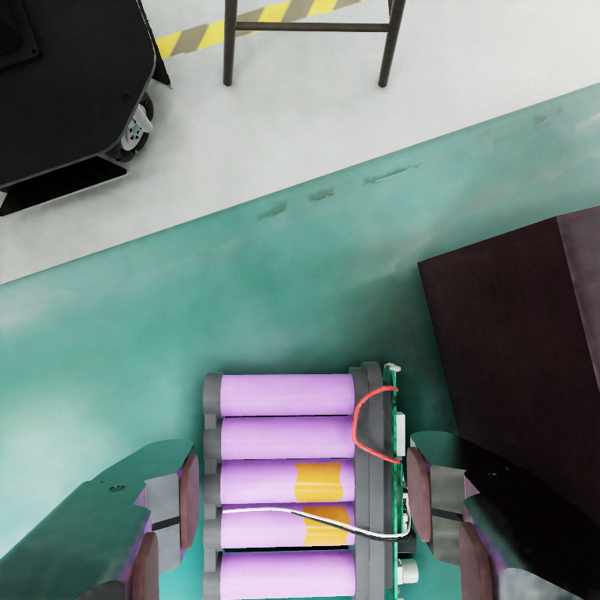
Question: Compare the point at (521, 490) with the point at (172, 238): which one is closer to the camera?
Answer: point at (521, 490)

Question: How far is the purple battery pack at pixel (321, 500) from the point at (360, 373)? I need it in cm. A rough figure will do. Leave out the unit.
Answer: 6

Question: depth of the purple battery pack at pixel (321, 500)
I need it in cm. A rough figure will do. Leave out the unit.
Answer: 21

